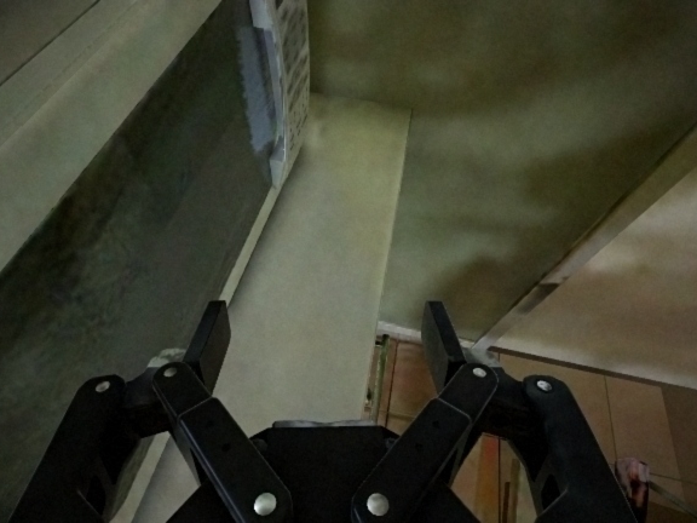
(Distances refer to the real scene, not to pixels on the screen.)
Measure the spot at pixel (x=196, y=409) to the spot at pixel (x=235, y=266), straight line.
30.1 cm
Depth estimate for the spot at pixel (x=491, y=438), please.
125.1 cm
Work out whether the spot at pixel (x=196, y=409) or the spot at pixel (x=346, y=36) is the more distant one.
the spot at pixel (x=346, y=36)
How far is the spot at pixel (x=346, y=36) from the spot at pixel (x=491, y=438)?
121.6 cm
